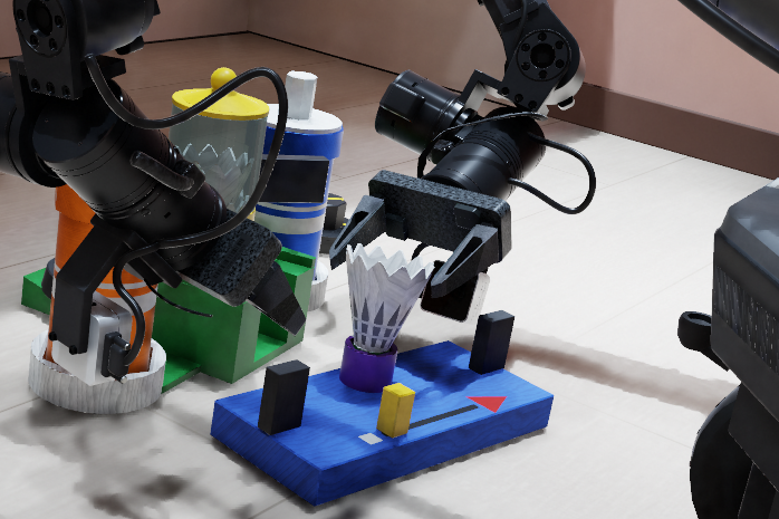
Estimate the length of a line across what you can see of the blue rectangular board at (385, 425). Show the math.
Real span ~ 9.6 cm
Endpoints: (360, 350), (403, 476)
Span in pixels = sqrt((403 - 360)**2 + (476 - 350)**2) = 133 px
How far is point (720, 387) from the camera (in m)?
1.137
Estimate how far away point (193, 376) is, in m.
1.020
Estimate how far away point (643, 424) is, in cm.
104.8
